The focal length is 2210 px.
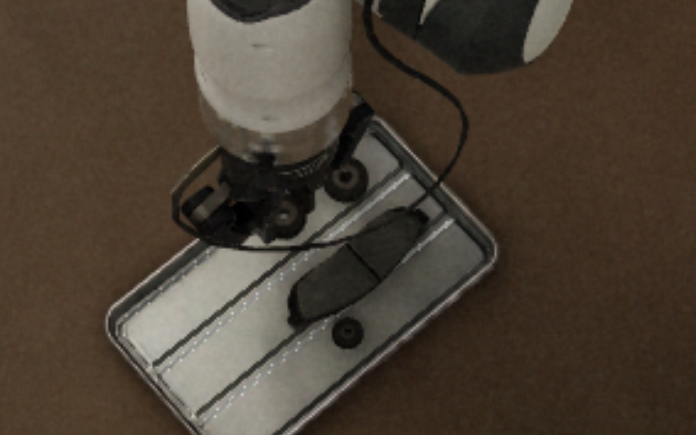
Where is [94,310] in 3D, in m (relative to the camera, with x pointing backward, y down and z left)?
(-1.471, 0.061, 0.166)

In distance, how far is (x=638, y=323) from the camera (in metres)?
1.470

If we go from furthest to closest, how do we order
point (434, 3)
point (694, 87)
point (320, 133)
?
1. point (694, 87)
2. point (320, 133)
3. point (434, 3)

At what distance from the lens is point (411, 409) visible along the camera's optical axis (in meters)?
1.448

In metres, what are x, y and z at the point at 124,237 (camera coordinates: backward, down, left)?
(-1.491, 0.013, 0.149)

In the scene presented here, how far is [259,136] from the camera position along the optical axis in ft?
4.043

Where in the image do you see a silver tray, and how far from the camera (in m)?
(257, 377), 1.449 m

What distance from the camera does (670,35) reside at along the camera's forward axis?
5.079 ft

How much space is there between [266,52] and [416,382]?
0.380 meters

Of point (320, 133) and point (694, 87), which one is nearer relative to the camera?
point (320, 133)

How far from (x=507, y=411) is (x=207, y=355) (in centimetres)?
19.9

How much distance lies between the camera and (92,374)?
145.4cm

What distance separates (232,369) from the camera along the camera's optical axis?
1.449 m

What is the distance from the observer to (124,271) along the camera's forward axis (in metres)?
1.482

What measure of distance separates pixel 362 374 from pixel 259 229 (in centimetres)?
11.9

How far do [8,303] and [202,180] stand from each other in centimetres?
15.3

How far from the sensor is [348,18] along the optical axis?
3.836 ft
